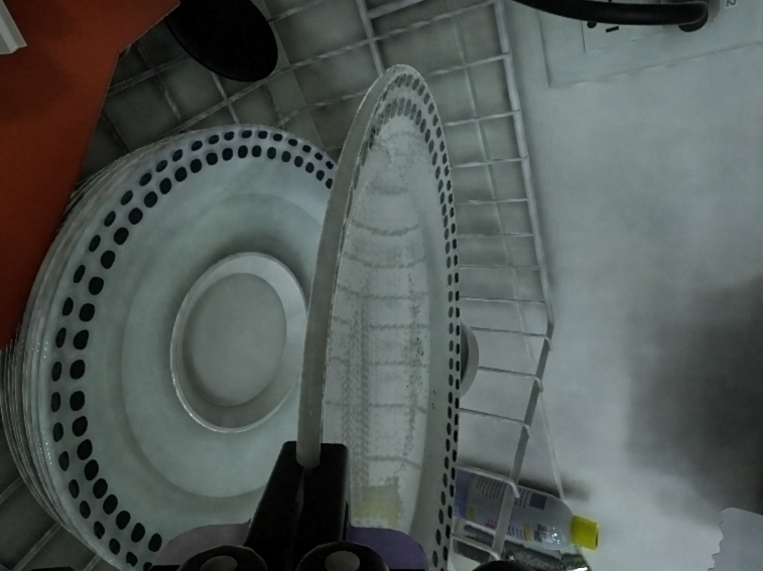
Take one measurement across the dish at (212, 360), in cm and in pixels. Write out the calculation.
True size ≈ 10.3 cm
Edges: (227, 432), (247, 251)
Size in the image = sqrt((247 - 227)^2 + (432 - 251)^2) = 182 px
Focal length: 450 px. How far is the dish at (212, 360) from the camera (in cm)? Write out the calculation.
Distance = focal length * true size / size in the image = 450 * 10.3 / 182 = 25.5 cm
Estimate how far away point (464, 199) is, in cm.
39.6
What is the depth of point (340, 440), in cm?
14.8
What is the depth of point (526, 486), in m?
0.630
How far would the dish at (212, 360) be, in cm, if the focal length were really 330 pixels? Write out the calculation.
Distance = focal length * true size / size in the image = 330 * 10.3 / 182 = 18.7 cm
